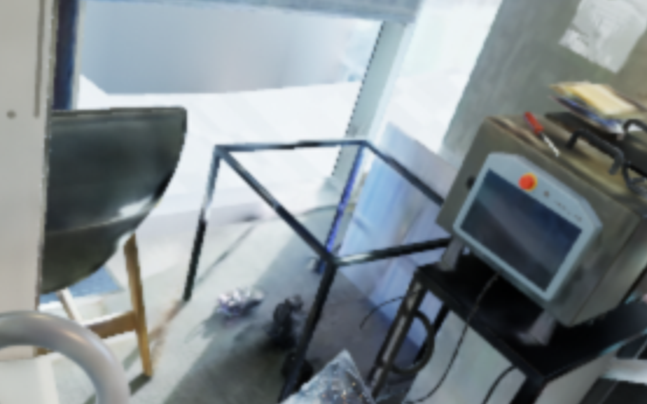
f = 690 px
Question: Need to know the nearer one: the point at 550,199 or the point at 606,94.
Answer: the point at 550,199

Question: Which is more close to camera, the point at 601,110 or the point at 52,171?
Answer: the point at 52,171

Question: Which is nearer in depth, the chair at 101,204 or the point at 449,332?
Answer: the chair at 101,204

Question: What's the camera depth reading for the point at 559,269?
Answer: 1.55 m

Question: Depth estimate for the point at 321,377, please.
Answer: 2.01 m

